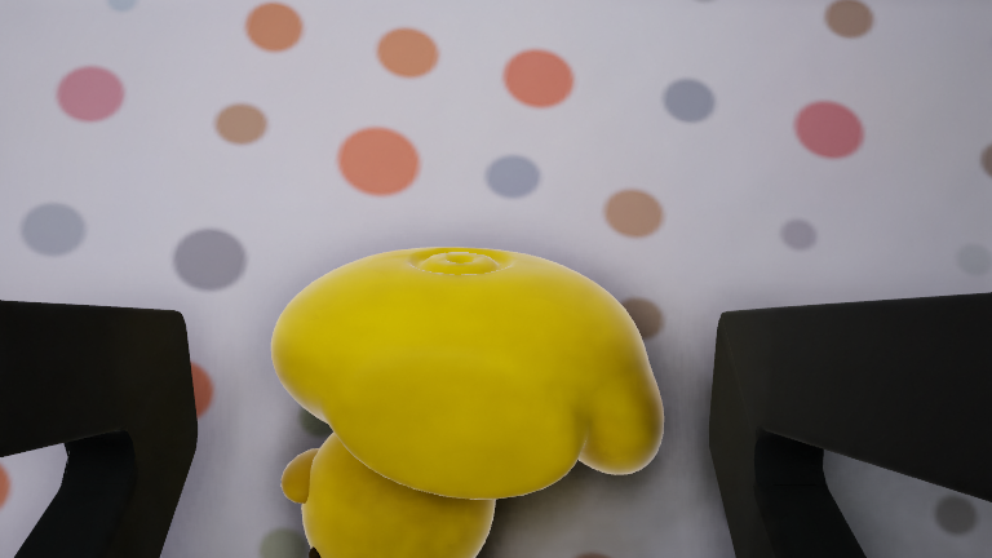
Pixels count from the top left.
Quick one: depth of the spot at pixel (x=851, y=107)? 10.9 cm
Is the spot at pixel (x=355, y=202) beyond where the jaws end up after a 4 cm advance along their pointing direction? No
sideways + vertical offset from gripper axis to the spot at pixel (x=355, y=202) Left by 1.3 cm, up by 1.2 cm
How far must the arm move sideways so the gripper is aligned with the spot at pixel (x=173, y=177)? Left by 3.5 cm
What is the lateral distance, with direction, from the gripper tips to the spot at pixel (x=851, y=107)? Right by 4.8 cm
